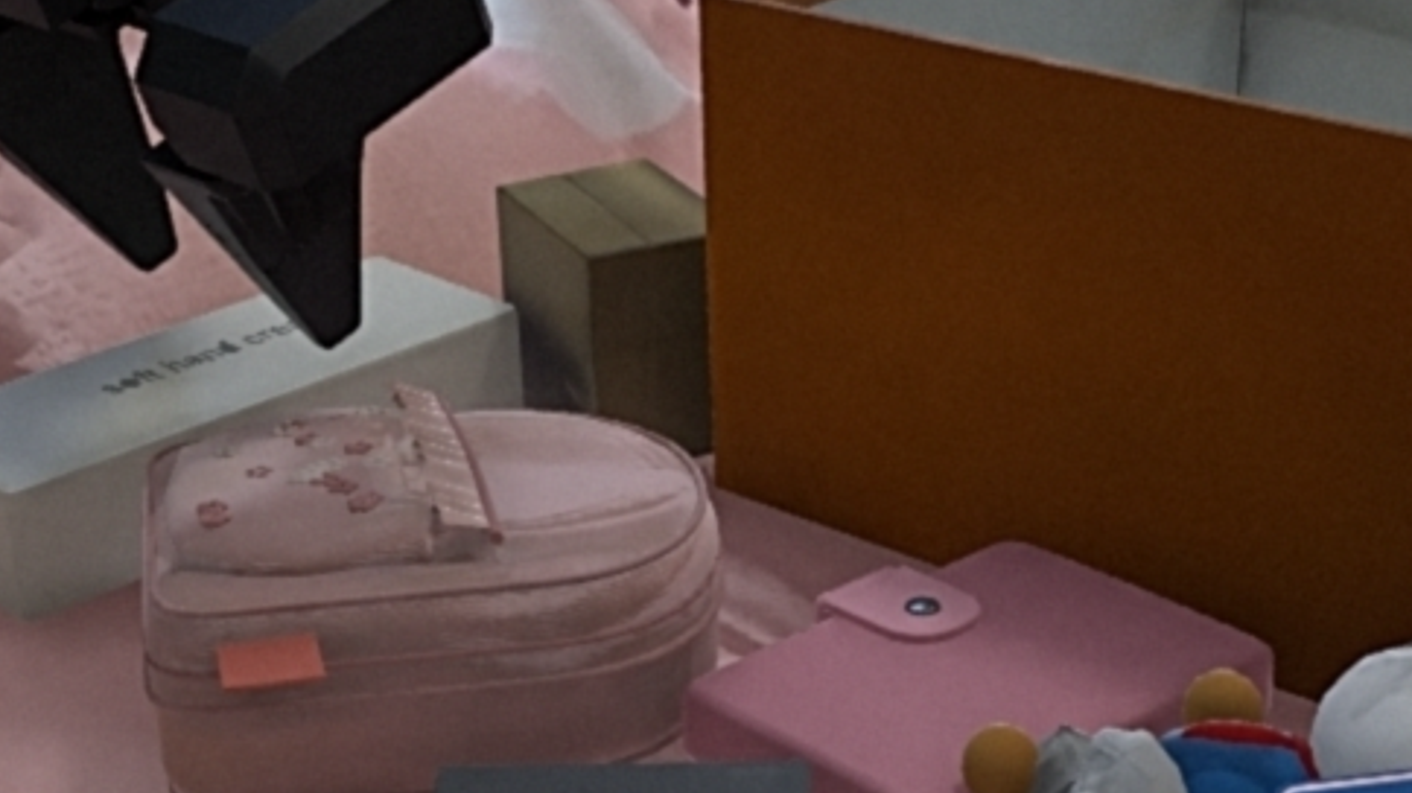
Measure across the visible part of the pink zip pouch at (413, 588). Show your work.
Real size ≈ 10.9 cm
Opposite edges: (143, 616), (720, 558)
Size in pixels = √((720 − 143)² + (616 − 558)²) = 580 px
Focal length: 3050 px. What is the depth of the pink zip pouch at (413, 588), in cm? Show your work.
Depth = focal length × real size ÷ size in pixels = 3050 × 10.9 ÷ 580 = 57.3 cm
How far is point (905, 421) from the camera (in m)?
0.632
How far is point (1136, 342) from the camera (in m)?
0.580
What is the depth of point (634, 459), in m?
0.594
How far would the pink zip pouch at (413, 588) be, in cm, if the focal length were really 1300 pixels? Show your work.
Depth = focal length × real size ÷ size in pixels = 1300 × 10.9 ÷ 580 = 24.4 cm
